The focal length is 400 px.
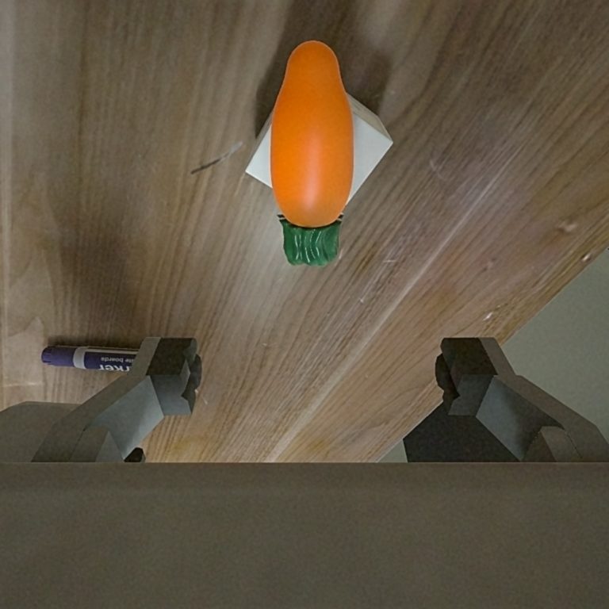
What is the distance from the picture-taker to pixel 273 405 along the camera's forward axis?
1.295ft

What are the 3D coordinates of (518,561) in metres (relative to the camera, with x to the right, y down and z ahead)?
(0.034, 0.041, 0.063)

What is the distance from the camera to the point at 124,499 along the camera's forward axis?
2.79 inches

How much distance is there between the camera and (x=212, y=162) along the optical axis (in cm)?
24.8

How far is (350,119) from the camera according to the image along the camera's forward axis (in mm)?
161

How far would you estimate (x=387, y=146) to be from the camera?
0.629ft

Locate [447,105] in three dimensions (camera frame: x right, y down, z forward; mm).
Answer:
(82, -114, 227)

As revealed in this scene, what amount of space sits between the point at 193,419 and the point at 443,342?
34.5 cm

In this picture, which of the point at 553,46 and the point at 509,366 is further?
the point at 553,46

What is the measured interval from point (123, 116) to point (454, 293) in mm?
257

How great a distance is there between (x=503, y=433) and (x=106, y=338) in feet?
1.055

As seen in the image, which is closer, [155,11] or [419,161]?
[155,11]

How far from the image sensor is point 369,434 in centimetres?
42.4

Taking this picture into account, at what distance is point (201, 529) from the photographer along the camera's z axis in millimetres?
67

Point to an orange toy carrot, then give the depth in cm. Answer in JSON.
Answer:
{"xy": [319, 93], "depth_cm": 15.0}

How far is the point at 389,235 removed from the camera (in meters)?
0.279

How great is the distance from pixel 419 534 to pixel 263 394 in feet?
1.073
